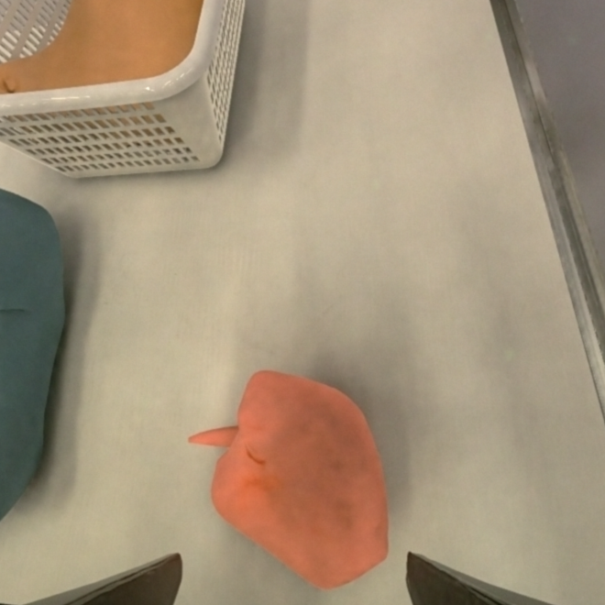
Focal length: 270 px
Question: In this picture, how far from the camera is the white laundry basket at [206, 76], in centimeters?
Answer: 22.9

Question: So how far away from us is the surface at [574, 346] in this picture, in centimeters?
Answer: 20.1

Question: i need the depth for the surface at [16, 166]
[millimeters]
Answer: 350

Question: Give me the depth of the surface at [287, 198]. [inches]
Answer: 11.0

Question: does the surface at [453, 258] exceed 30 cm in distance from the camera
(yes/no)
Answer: no

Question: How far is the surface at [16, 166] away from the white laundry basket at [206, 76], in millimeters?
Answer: 306

